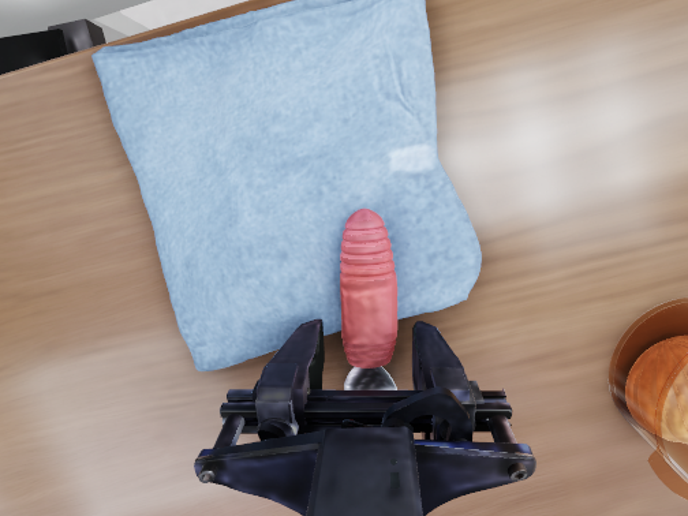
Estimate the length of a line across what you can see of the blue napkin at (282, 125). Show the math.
Real span ~ 14.5 cm
Edges: (254, 11), (334, 332)
Span in the image = sqrt((334 - 254)**2 + (332 - 11)**2) = 331 px
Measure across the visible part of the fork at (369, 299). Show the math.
Real span ~ 2.4 cm
Edges: (341, 299), (396, 299)
Span in the image = 396 - 341 = 55 px
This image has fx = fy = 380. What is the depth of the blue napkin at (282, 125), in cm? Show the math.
Depth = focal length * real span / span in the image = 380 * 14.5 / 331 = 16.6 cm
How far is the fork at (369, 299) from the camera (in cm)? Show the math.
Depth = focal length * real span / span in the image = 380 * 2.4 / 55 = 16.6 cm
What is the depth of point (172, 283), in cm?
18.1
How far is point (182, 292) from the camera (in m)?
0.181
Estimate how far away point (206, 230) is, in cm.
16.8
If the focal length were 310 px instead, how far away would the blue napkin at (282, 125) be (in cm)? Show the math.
Depth = focal length * real span / span in the image = 310 * 14.5 / 331 = 13.6 cm
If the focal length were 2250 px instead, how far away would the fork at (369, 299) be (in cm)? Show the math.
Depth = focal length * real span / span in the image = 2250 * 2.4 / 55 = 98.2 cm
